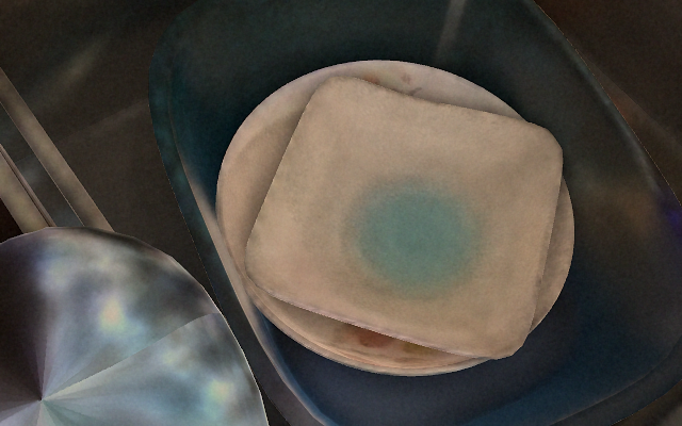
The photo places the white square dish near column 452, row 252 at a depth of 471 millimetres.
The spot at pixel column 301, row 349 has a depth from the camera of 453 millimetres.
The camera is separated from the sink rack near column 90, row 211 by 321 millimetres.
The camera is separated from the spot at pixel column 679, row 85 by 537 millimetres.
The camera sees the spot at pixel column 361, row 41 at a depth of 515 millimetres.
The white square dish near column 452, row 252 and the sink rack near column 90, row 211 are 227 millimetres apart.
A straight line from the spot at pixel column 262, row 76 to the spot at pixel column 345, row 0 would be 70 millimetres long.
Measured from the camera, the spot at pixel column 345, row 0 is 491 millimetres away.
